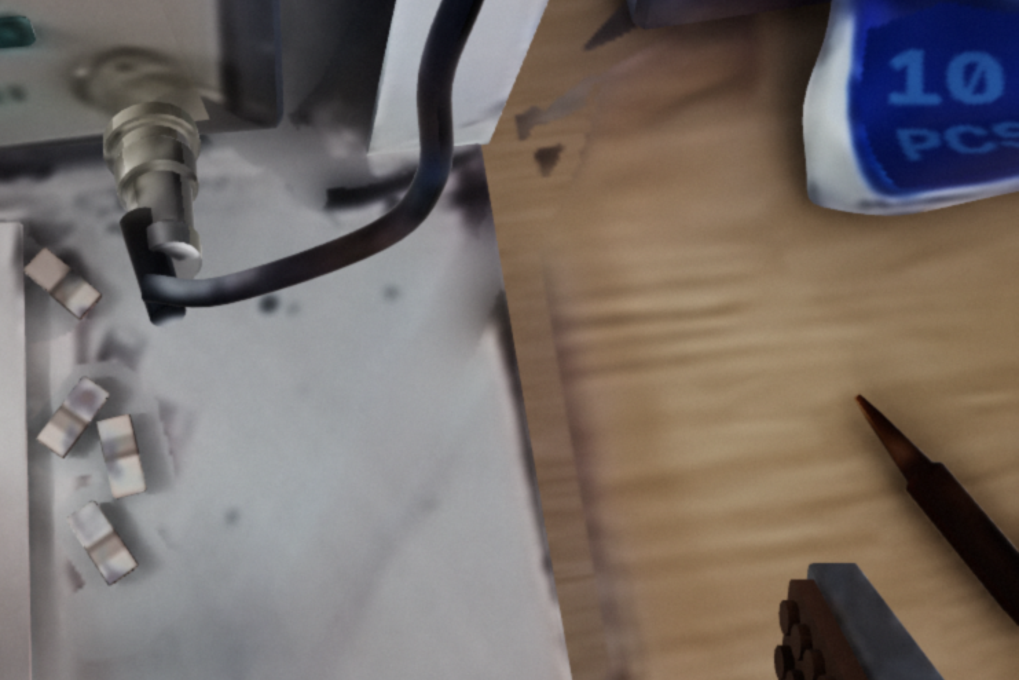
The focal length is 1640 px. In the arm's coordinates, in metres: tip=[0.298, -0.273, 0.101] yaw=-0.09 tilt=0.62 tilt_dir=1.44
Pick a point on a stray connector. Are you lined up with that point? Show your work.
Stray connector: at (107, 551)
Spot straight below the gripper: (319, 647)
Error right in the picture ≈ -0.041 m
Error up in the picture ≈ 0.018 m
Picture right, in the arm's axes = (cos(yaw), sin(yaw)) = (cos(-0.09), sin(-0.09)) = (0.996, -0.090)
Picture up, in the arm's axes = (-sin(yaw), cos(yaw)) = (0.090, 0.996)
Move = error right × picture right + error up × picture up = -0.041 × (0.996, -0.090) + 0.018 × (0.090, 0.996) = (-0.039, 0.022) m
New position = tip + move = (0.298, -0.273) + (-0.039, 0.022) = (0.259, -0.251) m
Length of the move = √((-0.039)² + 0.022²) = 0.045 m
Lined up (within 0.02 m)? 0.045 ≥ 0.02, so no
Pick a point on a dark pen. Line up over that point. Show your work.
Dark pen: at (988, 556)
Spot straight below the gripper: (319, 647)
Error right in the picture ≈ 0.133 m
Error up in the picture ≈ 0.018 m
Picture right, in the arm's axes = (cos(yaw), sin(yaw)) = (cos(-0.09), sin(-0.09)) = (0.996, -0.090)
Picture up, in the arm's axes = (-sin(yaw), cos(yaw)) = (0.090, 0.996)
Move = error right × picture right + error up × picture up = 0.133 × (0.996, -0.090) + 0.018 × (0.090, 0.996) = (0.134, 0.006) m
New position = tip + move = (0.298, -0.273) + (0.134, 0.006) = (0.432, -0.267) m
Length of the move = √(0.134² + 0.006²) = 0.134 m
Lined up before the move (within 0.02 m)? 0.134 ≥ 0.02, so no
